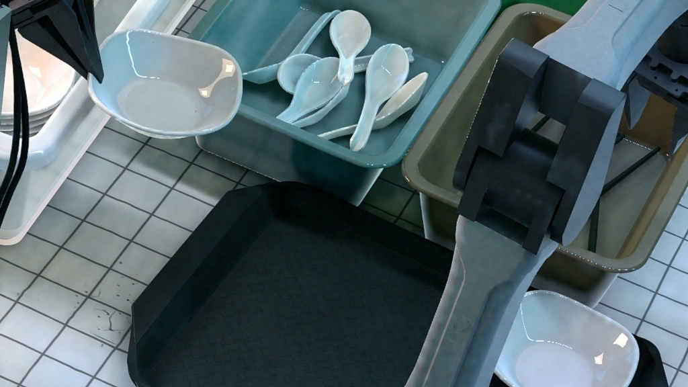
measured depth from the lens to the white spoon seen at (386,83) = 2.35 metres
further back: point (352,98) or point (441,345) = point (352,98)
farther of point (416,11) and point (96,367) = point (416,11)
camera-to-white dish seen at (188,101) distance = 2.07 metres
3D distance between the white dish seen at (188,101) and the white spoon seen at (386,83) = 0.33 metres
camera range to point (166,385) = 2.03 metres
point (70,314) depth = 2.08 metres
